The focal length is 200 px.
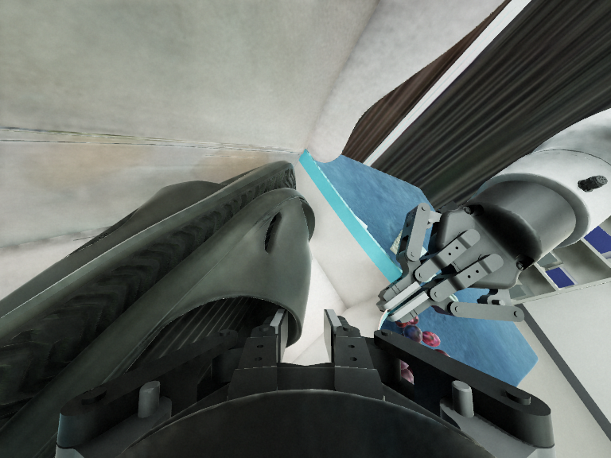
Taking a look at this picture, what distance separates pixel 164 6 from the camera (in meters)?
0.101

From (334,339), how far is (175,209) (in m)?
0.128

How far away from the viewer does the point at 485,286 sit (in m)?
0.177

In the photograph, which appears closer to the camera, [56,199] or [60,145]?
[60,145]

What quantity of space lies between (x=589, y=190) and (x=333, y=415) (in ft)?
0.883

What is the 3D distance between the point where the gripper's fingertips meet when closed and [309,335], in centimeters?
9.8

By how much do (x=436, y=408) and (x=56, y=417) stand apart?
0.141 metres

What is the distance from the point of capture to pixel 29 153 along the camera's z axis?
0.111 metres

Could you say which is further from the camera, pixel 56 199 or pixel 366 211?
pixel 366 211

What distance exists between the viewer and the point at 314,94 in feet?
0.666

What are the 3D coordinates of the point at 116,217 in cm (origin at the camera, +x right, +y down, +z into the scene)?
(-16.9, -1.0, 18.1)

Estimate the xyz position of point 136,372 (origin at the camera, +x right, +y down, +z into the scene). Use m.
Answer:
(-0.058, 0.049, 0.069)

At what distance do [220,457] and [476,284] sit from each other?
0.738ft

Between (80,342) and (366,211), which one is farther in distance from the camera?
(366,211)

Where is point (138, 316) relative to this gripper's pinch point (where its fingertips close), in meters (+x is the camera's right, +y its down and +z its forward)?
(-0.083, -0.025, -0.042)

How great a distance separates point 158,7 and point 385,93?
0.177 meters

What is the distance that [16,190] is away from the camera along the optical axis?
0.400ft

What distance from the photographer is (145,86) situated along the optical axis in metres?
0.121

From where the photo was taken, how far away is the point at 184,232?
0.408 ft

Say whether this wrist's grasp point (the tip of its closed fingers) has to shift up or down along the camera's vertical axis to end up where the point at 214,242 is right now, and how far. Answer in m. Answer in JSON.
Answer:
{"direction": "up", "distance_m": 0.059}

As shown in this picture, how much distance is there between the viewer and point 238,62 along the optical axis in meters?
0.140

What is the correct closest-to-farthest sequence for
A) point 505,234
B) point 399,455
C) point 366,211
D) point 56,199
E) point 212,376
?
point 399,455
point 212,376
point 56,199
point 505,234
point 366,211

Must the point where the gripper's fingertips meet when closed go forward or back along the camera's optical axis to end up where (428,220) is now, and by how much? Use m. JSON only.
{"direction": "forward", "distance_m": 0.049}

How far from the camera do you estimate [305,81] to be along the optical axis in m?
0.185

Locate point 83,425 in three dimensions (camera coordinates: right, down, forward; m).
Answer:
(-0.056, 0.050, 0.051)

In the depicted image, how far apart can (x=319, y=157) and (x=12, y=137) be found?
0.750 ft

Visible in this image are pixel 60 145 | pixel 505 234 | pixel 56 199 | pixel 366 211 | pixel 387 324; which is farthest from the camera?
pixel 366 211
